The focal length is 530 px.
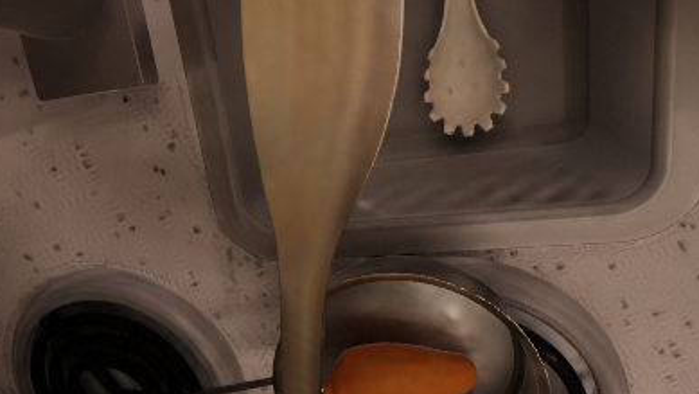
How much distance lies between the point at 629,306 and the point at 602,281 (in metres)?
0.015

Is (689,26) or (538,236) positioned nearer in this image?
(689,26)

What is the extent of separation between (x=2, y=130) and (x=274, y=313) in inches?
6.20

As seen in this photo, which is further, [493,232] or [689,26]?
[493,232]

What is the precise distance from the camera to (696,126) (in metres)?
0.199

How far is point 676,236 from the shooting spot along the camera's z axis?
21.4cm

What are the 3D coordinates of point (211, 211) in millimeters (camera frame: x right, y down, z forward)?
(-63, 6, 235)

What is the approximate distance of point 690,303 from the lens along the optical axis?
22.1 centimetres

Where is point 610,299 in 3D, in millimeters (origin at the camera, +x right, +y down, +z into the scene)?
(100, 40, 225)

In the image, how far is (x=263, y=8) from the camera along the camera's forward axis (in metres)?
0.105

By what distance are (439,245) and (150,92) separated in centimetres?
13.8

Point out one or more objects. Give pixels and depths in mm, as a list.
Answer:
- cream utensil [471,92]: 268 mm
- orange vegetable [378,375]: 194 mm

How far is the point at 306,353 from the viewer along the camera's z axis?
0.129m

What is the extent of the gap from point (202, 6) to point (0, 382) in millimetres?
249

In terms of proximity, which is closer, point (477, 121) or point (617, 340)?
point (617, 340)

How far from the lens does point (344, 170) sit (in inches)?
4.45

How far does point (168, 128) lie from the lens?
22.6 cm

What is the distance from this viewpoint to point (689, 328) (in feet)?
0.735
